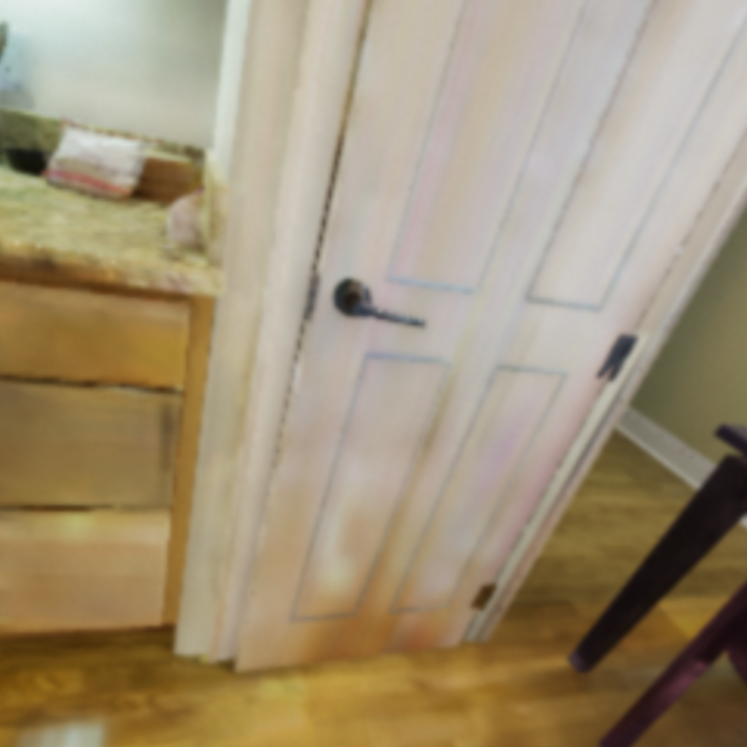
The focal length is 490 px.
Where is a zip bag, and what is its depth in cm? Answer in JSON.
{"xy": [110, 165], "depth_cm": 92.1}
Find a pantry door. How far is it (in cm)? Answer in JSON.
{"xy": [472, 190], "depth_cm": 67.2}
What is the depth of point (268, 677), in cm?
114.0
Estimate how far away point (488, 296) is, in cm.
76.6
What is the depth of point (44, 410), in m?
0.736
